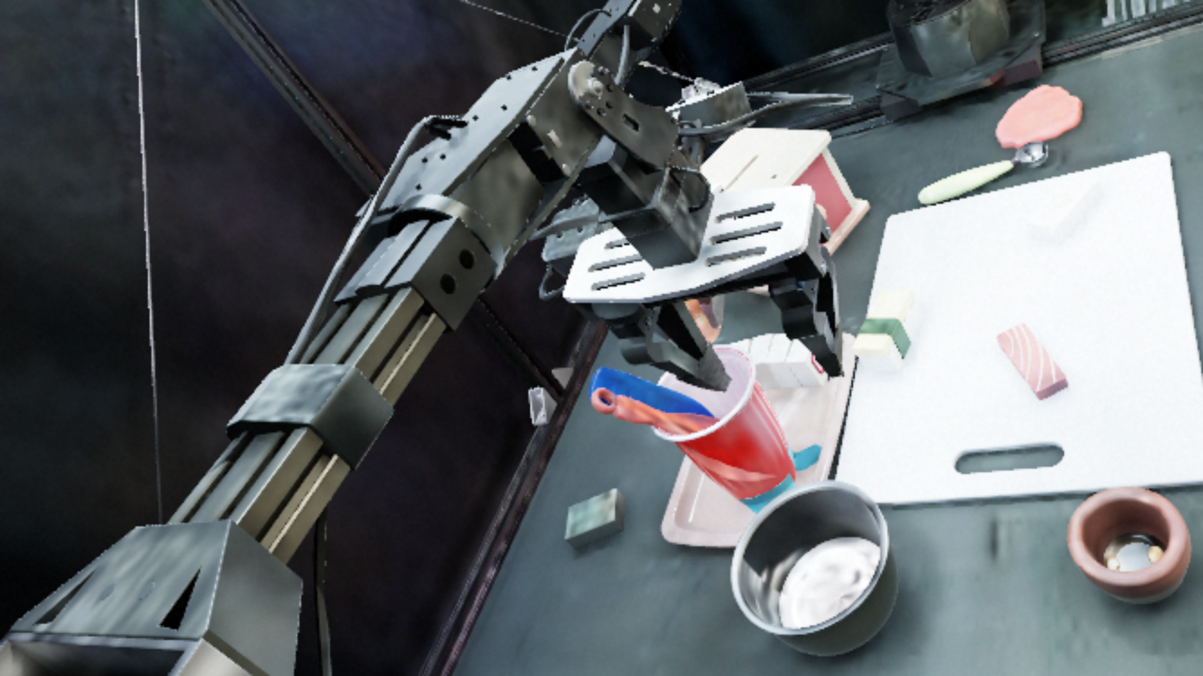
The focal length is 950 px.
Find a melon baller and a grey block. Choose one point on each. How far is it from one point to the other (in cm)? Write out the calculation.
Melon baller: at (1036, 152), depth ≈ 97.1 cm
Grey block: at (594, 527), depth ≈ 85.6 cm
Gap in the image plane ≈ 55.8 cm
Depth gap = 97.1 − 85.6 = 11.5 cm
Distance = √(gap in the image plane² + depth gap²) = √(55.8² + 11.5²) = 57.0 cm
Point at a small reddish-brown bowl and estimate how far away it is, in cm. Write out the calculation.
Pixel: (1115, 541)
Opposite edges: (1129, 486), (1129, 601)
Size in pixels = 601 − 486 = 115 px
True size ≈ 7.0 cm
Distance from the camera = focal length × true size ÷ size in pixels = 950 × 7.0 ÷ 115 = 57.8 cm
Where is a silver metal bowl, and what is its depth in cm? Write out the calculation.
Pixel: (817, 561)
Opposite edges: (791, 488), (835, 654)
Size in pixels = √((835 − 791)² + (654 − 488)²) = 172 px
True size ≈ 11.9 cm
Distance from the camera = focal length × true size ÷ size in pixels = 950 × 11.9 ÷ 172 = 65.7 cm
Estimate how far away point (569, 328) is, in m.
1.112
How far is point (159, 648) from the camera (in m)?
0.222
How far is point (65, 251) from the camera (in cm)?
66.8
